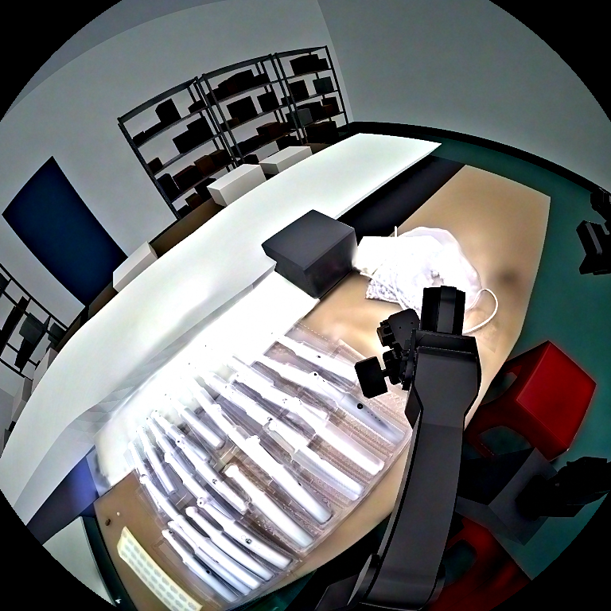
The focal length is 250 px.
The dark grey box near x=328, y=254 has a width of 207 millimetres.
